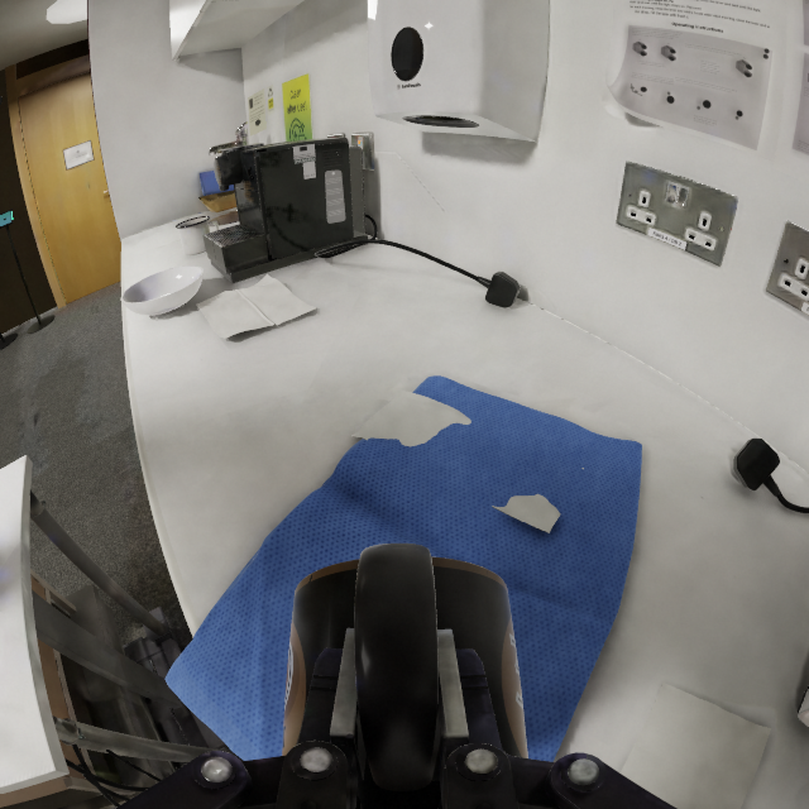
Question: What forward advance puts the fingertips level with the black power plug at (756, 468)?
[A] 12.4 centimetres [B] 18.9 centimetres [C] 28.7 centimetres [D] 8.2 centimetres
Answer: B

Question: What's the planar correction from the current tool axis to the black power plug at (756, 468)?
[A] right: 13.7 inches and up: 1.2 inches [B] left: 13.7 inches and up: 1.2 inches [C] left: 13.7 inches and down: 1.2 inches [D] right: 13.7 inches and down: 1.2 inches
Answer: D

